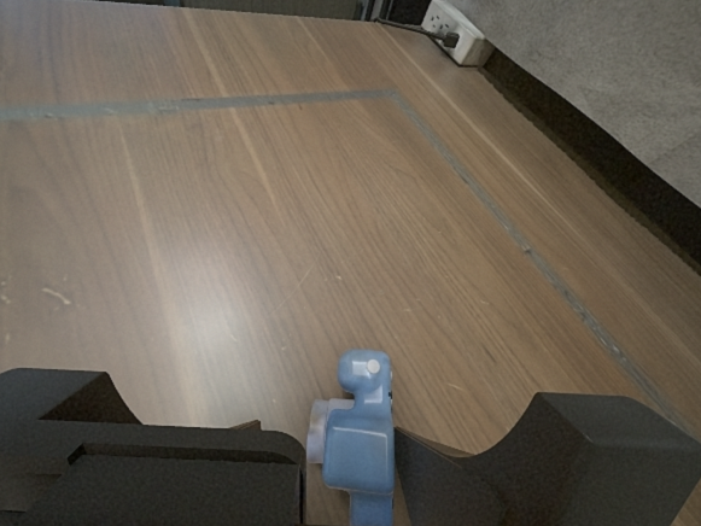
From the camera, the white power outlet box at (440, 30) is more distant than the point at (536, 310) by 240 mm.
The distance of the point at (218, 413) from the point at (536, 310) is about 294 mm.
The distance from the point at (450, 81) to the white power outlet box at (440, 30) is 135 mm.
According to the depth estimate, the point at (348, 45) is 426 mm from the camera.
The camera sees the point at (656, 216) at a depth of 412 mm.
